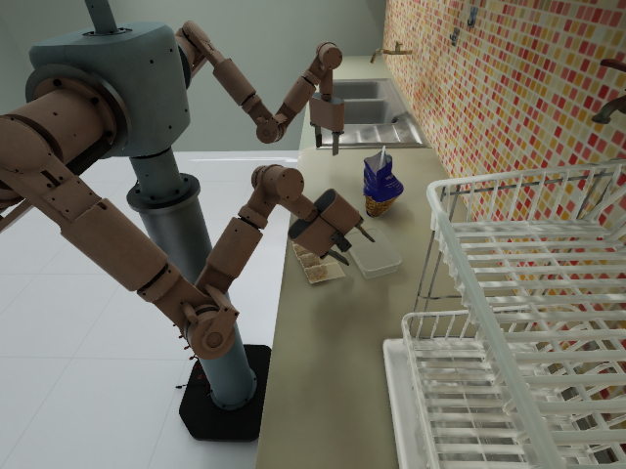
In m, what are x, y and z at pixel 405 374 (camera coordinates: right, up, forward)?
(0.184, -0.279, 0.673)

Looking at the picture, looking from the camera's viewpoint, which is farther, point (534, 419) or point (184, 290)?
point (184, 290)

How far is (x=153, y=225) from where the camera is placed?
878 mm

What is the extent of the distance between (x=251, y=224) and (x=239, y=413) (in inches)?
46.63

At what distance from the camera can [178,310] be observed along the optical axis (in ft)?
1.74

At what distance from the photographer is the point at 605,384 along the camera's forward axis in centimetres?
31.2

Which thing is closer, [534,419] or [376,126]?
[534,419]

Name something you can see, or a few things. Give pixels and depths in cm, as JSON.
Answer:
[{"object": "blue peanut pouch", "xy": [381, 183], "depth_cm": 105.0}, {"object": "white dish drying rack", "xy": [518, 405], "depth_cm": 24.9}, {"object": "wall tap", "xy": [605, 117], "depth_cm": 47.9}]

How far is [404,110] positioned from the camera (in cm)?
187.6

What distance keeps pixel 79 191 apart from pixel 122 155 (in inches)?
11.47

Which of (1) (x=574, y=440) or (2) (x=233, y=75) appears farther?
(2) (x=233, y=75)

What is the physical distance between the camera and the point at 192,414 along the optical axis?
1471mm

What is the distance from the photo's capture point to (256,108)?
1.06 meters

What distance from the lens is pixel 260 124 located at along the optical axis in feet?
3.33

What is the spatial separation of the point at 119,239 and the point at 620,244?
67.4 cm

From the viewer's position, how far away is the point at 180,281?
526 millimetres

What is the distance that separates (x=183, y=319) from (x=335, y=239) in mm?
384

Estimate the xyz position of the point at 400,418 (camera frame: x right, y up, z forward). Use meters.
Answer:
(0.156, -0.329, 0.604)
